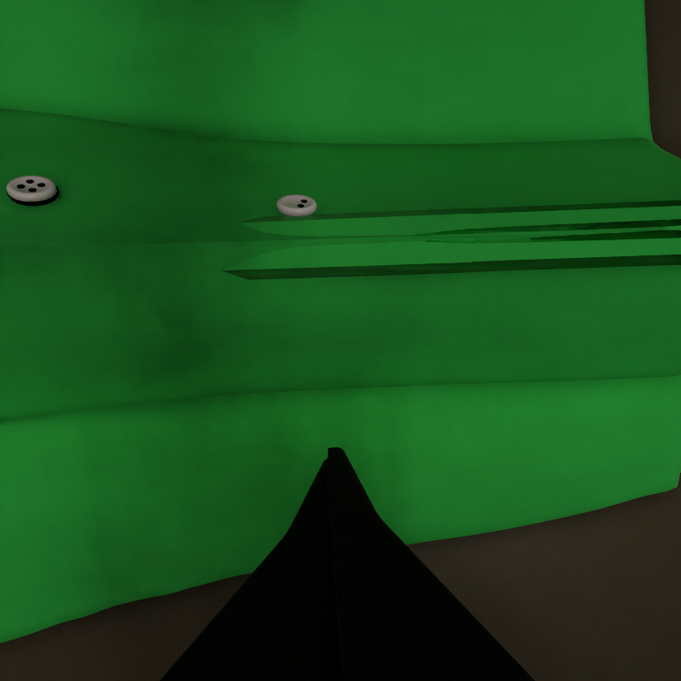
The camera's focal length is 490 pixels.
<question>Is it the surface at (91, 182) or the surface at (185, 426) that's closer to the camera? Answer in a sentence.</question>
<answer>The nearer one is the surface at (91, 182).</answer>
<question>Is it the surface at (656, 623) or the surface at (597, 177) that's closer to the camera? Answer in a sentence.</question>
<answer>The nearer one is the surface at (597, 177).</answer>
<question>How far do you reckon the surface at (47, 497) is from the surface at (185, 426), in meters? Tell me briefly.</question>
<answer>Approximately 0.052m.</answer>
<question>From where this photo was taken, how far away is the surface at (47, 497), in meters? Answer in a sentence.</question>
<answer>The depth is 0.171m.</answer>
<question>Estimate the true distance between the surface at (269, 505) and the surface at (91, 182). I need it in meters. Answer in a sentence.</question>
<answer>The distance is about 0.120m.</answer>
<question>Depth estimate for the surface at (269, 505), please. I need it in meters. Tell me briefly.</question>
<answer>About 0.179m.</answer>
